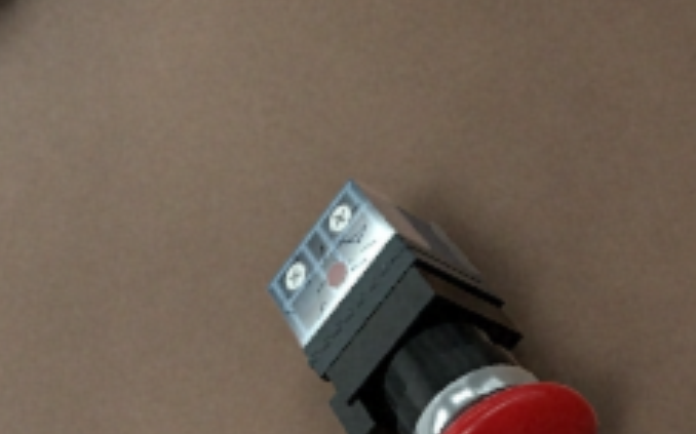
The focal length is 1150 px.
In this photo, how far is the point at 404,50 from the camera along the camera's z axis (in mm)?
314

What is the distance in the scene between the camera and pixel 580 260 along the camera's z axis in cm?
25.2

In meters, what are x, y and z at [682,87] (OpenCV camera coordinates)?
(0.071, -0.028, 0.250)

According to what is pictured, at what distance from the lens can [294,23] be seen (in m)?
0.35

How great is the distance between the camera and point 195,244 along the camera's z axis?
348 mm

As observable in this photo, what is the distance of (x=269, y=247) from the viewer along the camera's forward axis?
325 millimetres

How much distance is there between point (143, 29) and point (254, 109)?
0.08 metres

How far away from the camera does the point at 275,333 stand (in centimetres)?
31.1

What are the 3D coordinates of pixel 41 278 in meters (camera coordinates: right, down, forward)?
(-0.108, 0.022, 0.403)

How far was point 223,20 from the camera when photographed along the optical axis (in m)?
0.38

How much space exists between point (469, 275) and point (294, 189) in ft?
0.28

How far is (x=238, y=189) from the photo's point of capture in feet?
1.13

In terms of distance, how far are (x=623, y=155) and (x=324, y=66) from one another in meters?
0.11

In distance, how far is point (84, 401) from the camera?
361 mm

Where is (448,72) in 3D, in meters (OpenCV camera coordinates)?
(0.026, -0.037, 0.300)
